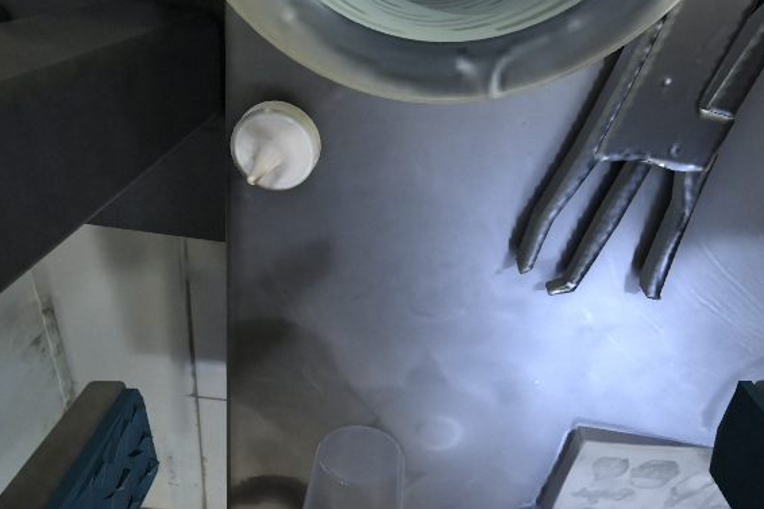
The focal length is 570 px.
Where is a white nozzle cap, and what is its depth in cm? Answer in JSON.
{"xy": [265, 154], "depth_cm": 26.1}
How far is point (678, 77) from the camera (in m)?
0.250
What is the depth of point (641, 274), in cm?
31.3
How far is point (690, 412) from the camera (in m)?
0.367
